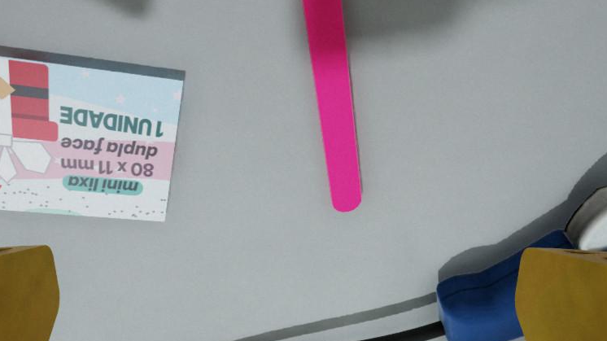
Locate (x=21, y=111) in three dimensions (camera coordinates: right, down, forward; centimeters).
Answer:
(-7.6, -1.6, 15.4)

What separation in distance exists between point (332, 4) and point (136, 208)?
85 mm

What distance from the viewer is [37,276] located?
110mm

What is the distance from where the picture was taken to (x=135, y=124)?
162 millimetres

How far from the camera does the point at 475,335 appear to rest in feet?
0.709

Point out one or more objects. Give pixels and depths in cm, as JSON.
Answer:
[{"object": "card", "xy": [1, 122], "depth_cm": 15.5}, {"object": "pink stick", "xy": [321, 37], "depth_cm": 15.8}]

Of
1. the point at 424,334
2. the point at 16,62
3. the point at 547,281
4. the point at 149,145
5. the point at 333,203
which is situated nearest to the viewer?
the point at 547,281

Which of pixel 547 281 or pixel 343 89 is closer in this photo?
pixel 547 281

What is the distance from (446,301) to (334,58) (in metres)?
0.104

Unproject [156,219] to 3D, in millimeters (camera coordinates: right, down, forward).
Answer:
(-47, 15, 183)

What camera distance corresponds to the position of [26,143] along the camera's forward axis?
16.0 centimetres

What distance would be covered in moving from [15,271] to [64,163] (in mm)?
70

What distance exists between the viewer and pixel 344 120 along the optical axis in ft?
0.572

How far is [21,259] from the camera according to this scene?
10.3 cm

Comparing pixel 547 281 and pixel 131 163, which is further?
pixel 131 163

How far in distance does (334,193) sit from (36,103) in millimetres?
92

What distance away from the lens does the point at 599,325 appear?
0.294 feet

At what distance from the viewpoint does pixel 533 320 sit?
0.375ft
